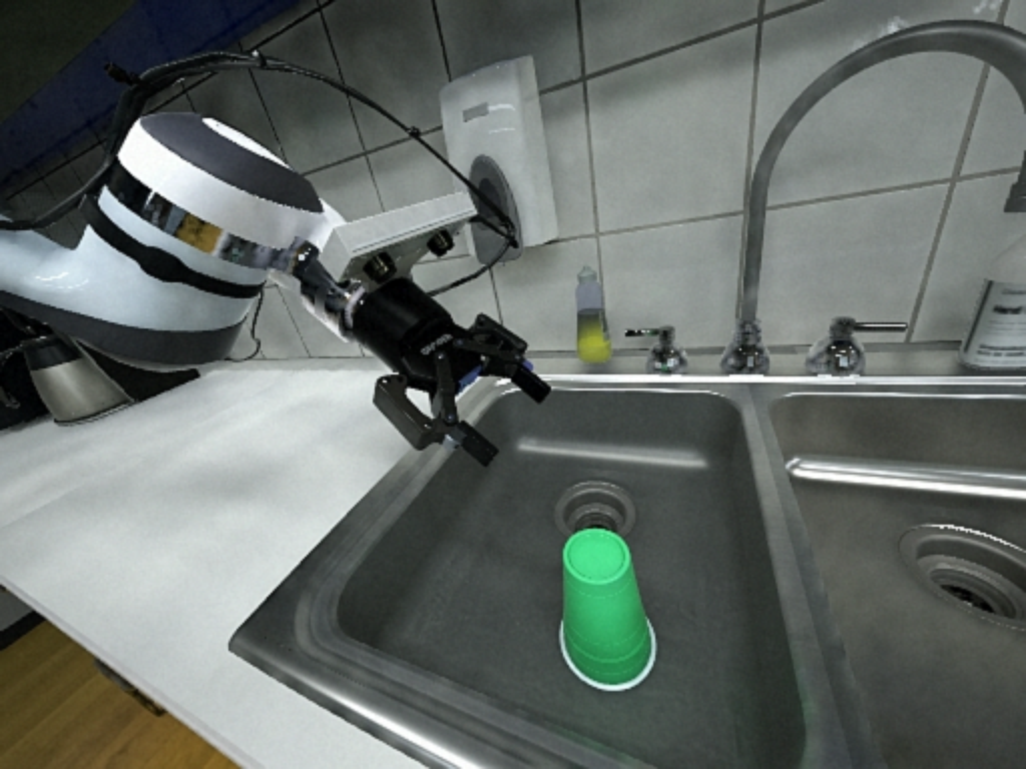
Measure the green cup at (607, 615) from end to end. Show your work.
Actual span ≈ 14.0 cm
Edges: (607, 531), (607, 690)
Span in the image = 690 - 531 = 159 px
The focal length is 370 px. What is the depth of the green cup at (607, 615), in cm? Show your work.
Distance from the camera = focal length × actual span / span in the image = 370 × 14.0 / 159 = 32.6 cm
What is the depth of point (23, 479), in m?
0.667
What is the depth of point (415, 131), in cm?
30.0
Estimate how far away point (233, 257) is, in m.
0.250
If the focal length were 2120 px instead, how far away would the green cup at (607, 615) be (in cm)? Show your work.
Distance from the camera = focal length × actual span / span in the image = 2120 × 14.0 / 159 = 186.7 cm
